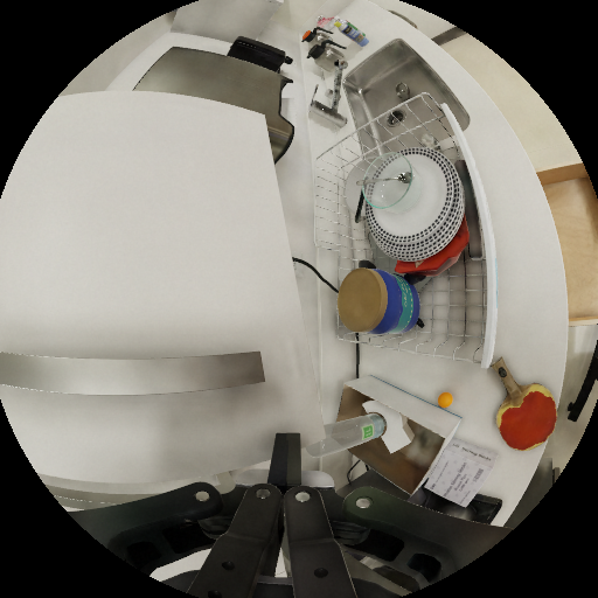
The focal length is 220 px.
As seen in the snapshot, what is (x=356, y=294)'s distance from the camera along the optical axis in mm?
490

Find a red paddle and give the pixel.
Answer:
(522,401)

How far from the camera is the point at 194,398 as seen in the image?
84 mm

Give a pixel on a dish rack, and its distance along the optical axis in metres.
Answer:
[352,196], 0.664 metres

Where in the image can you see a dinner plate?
[457,201]

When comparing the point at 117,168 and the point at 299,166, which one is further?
the point at 299,166

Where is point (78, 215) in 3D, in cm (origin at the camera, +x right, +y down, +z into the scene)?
(-12.6, -4.8, 7.1)

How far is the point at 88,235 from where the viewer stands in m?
0.074

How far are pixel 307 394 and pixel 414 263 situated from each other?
444 millimetres

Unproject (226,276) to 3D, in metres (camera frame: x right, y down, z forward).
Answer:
(-0.040, -0.012, 0.114)

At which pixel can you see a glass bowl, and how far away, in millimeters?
(386, 196), 504 millimeters

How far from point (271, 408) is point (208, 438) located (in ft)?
0.119

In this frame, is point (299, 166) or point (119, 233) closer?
point (119, 233)

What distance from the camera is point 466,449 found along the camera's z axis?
1.041 feet

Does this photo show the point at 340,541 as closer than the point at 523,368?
Yes

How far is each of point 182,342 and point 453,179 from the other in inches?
20.89

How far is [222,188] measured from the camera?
13.3 centimetres

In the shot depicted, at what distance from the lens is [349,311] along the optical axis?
19.92 inches

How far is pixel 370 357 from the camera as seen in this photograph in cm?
64.0

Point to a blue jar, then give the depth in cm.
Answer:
(405, 313), 46.4 cm

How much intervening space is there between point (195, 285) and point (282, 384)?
0.226ft

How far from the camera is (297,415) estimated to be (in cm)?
10.7
